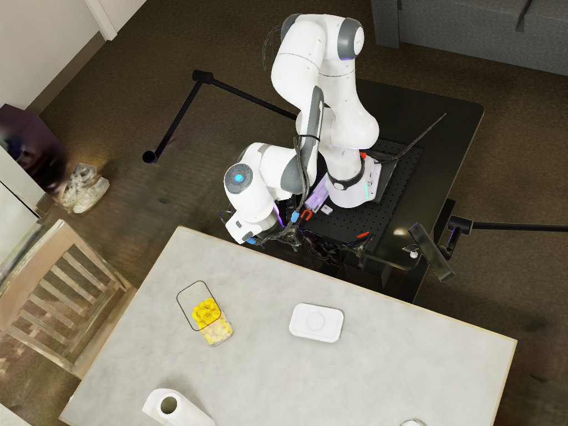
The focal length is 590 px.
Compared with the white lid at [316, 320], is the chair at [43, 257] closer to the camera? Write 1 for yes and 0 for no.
0

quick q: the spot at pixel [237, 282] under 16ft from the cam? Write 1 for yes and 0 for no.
1

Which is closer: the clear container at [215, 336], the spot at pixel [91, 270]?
Comparing the clear container at [215, 336] with the spot at pixel [91, 270], the nearer to the camera is the clear container at [215, 336].

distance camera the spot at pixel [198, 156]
The spot at pixel [198, 156] sits 11.0ft from the camera.

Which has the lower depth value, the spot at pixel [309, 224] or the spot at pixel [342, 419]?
Between the spot at pixel [309, 224] and the spot at pixel [342, 419], the one that comes first in depth is the spot at pixel [342, 419].

